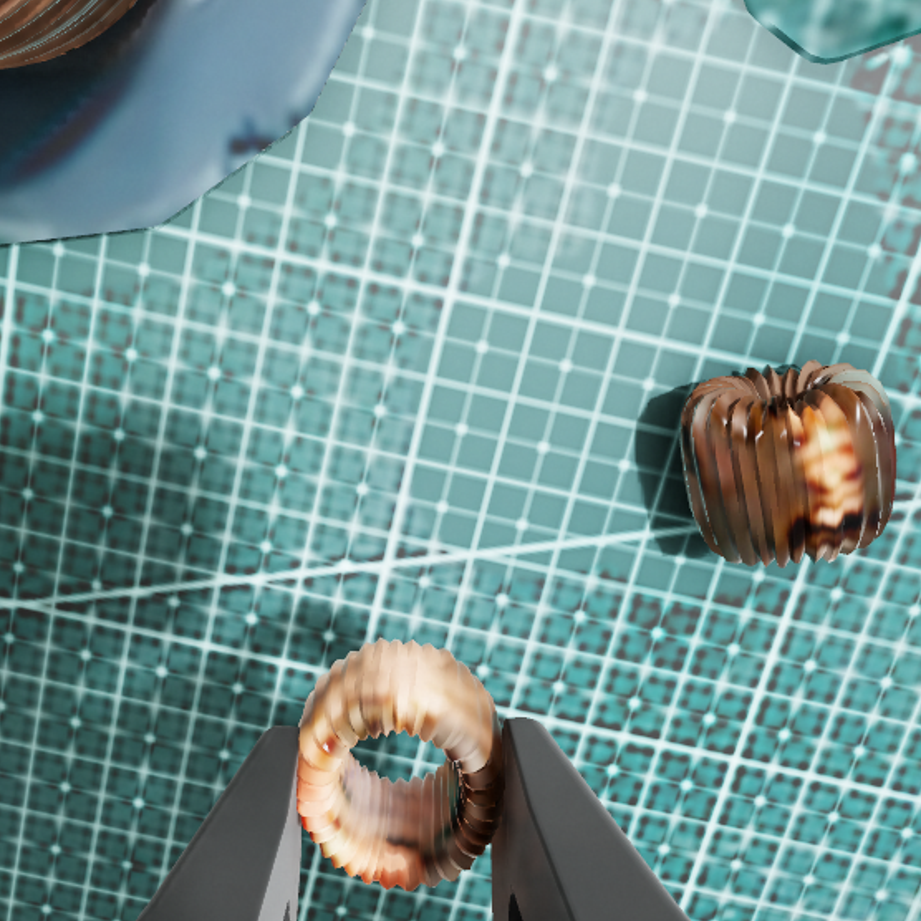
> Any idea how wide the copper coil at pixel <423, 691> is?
17 mm
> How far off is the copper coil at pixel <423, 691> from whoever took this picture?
101 mm
